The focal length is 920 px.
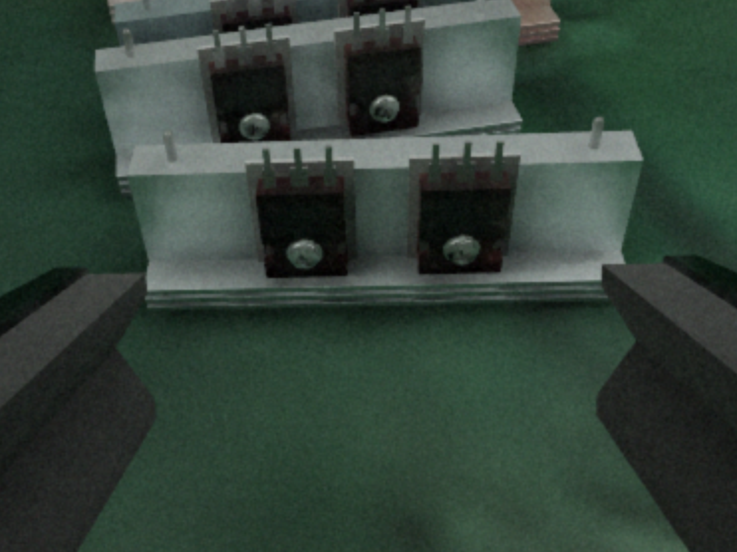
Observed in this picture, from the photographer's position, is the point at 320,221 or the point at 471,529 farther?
the point at 320,221

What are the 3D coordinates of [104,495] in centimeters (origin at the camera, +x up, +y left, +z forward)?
(-2.2, 2.7, 9.2)

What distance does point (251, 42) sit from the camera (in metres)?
0.192

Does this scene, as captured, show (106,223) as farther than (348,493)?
Yes

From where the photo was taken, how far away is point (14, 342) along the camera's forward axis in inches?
3.27

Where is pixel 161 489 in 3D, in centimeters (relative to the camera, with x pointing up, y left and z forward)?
(-3.6, 3.5, 15.2)

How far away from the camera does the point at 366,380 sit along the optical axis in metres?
0.168

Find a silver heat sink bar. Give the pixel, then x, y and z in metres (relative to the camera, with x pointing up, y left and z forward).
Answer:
(294, 197), at (0.014, 0.013, 0.162)

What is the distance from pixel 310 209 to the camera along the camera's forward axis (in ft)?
0.540

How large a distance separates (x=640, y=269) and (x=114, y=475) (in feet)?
0.210

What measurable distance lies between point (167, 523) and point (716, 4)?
207 mm

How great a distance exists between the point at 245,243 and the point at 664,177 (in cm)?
9.6

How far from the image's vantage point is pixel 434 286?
17.6 centimetres

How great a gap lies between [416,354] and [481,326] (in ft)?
0.048

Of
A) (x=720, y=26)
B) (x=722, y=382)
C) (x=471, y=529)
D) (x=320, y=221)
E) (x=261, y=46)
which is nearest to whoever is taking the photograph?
(x=722, y=382)

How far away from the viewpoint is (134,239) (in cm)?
19.6

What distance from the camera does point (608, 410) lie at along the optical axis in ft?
0.361

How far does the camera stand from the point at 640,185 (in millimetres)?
206
